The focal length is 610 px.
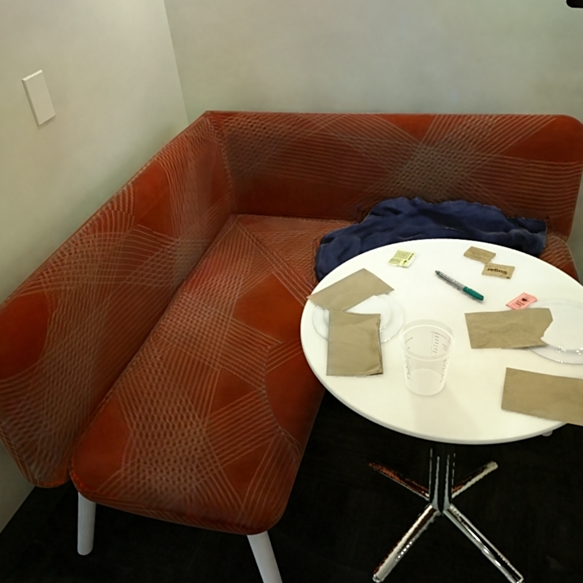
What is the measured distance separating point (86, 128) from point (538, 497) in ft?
5.42

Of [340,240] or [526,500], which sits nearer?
[526,500]

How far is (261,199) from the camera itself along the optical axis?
7.272 feet

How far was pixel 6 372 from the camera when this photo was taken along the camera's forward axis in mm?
1244

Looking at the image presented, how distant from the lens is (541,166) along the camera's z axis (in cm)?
188.0

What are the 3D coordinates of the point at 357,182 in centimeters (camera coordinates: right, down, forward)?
(22.5, -37.0, 207.0)

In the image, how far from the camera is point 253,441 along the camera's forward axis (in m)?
1.38

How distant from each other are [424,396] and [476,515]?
77.6cm

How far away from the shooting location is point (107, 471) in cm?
137.3

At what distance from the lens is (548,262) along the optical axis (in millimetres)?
1850

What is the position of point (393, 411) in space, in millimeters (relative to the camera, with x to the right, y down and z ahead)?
(176, 207, 1062)

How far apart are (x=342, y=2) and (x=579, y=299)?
3.972 feet

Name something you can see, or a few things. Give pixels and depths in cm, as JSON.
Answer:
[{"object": "clear plastic disc", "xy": [387, 304], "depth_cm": 127.5}, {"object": "clear cup", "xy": [438, 343], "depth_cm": 109.2}, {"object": "brown napkin", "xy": [580, 409], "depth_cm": 102.6}]

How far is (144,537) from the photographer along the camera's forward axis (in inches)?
67.54

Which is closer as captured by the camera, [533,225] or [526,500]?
[526,500]

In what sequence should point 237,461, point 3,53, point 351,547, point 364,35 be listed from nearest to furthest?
point 237,461
point 3,53
point 351,547
point 364,35

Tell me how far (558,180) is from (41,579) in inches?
73.88

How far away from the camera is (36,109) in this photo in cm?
156.9
